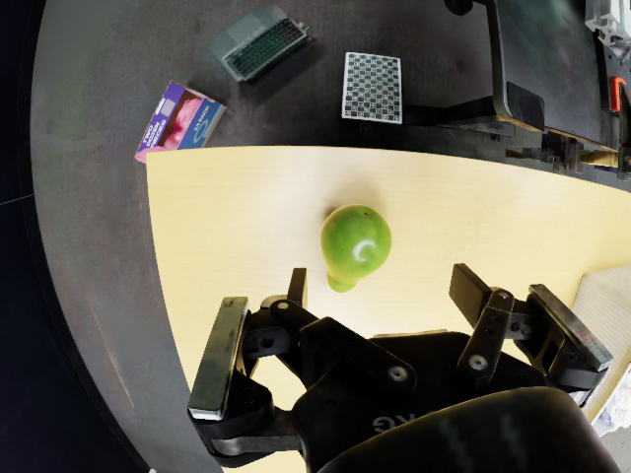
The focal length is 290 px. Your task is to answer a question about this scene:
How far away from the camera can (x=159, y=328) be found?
1246 mm

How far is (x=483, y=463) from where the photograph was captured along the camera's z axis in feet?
0.090

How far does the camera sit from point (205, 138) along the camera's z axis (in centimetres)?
94.3

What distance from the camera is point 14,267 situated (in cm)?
89.9

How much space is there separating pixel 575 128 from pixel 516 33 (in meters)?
0.105

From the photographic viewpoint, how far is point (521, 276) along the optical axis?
31.3cm

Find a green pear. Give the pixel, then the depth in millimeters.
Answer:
(344, 231), 235 millimeters

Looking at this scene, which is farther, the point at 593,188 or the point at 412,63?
the point at 412,63

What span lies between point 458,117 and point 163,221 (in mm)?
775

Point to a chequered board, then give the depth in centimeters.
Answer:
(369,91), 82.8 centimeters

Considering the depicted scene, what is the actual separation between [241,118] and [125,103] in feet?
1.757

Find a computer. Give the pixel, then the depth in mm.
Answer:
(291,40), 791 mm

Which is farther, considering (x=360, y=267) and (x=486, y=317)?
(x=360, y=267)

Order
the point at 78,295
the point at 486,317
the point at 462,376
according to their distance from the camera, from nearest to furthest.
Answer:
the point at 462,376, the point at 486,317, the point at 78,295

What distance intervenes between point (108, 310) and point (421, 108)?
1.724m

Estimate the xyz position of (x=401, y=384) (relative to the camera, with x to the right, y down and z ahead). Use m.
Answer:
(0.023, 0.039, 0.067)

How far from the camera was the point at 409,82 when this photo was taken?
2.963ft

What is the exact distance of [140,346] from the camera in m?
1.292

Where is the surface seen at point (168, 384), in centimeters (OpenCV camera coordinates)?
(-86.6, 87.2, 137.7)

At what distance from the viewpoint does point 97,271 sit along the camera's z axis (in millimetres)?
1159
